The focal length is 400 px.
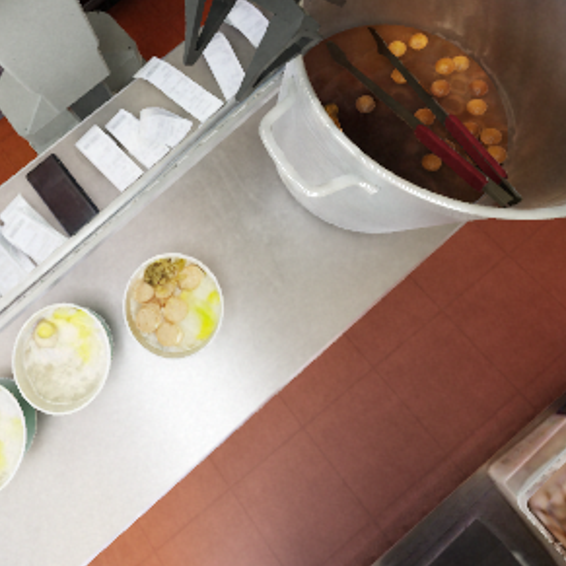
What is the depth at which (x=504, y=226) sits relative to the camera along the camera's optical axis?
1633 mm

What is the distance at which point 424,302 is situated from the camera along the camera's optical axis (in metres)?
1.596

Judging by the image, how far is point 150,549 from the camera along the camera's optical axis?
1.477m

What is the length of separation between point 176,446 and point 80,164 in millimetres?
514

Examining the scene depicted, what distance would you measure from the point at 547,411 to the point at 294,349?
3.617 ft

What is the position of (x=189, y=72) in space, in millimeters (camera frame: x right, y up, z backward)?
(-190, 426, -692)

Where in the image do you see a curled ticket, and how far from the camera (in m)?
[131,141], 0.678 m

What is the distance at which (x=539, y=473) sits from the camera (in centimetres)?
147.1

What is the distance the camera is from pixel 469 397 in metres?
1.630

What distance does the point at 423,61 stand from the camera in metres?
0.642

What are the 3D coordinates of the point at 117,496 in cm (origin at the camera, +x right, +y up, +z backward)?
(-29.1, -31.7, -71.8)

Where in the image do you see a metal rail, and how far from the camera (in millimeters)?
[141, 193], 673 millimeters

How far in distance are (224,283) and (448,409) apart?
1.096 m

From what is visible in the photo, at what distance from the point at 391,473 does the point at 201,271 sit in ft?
3.737

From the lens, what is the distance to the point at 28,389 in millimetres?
629

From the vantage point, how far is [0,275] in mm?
642
